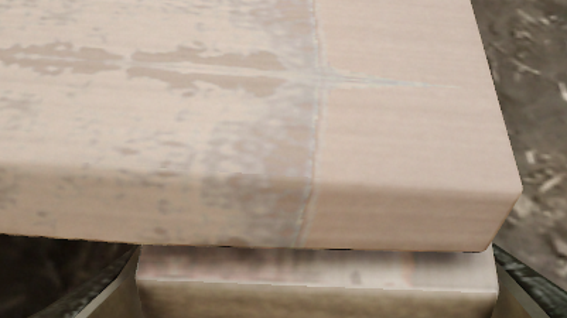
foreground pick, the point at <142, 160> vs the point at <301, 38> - The point at <142, 160>
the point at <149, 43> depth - 132 millimetres
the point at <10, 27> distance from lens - 133 millimetres
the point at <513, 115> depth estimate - 264 millimetres
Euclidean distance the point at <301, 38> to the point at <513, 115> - 150 millimetres
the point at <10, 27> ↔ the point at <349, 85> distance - 60 millimetres
